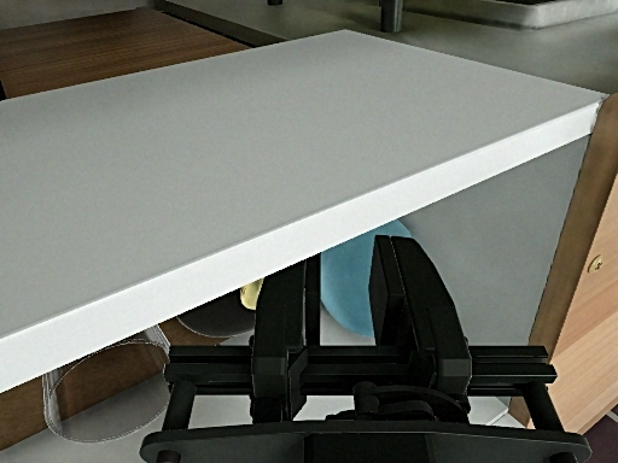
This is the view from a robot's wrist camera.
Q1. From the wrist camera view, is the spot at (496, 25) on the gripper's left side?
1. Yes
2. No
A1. 2

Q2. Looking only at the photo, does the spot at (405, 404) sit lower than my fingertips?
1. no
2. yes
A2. 2

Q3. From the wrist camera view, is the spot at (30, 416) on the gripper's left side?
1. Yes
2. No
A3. 1

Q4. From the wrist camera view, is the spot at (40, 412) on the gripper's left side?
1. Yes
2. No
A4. 1

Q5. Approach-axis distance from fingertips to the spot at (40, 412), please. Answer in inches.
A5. 0.3 inches.

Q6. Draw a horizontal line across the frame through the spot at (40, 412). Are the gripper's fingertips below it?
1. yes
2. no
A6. 2

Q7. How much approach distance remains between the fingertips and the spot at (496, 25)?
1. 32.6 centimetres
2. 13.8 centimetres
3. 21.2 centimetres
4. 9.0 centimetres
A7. 3

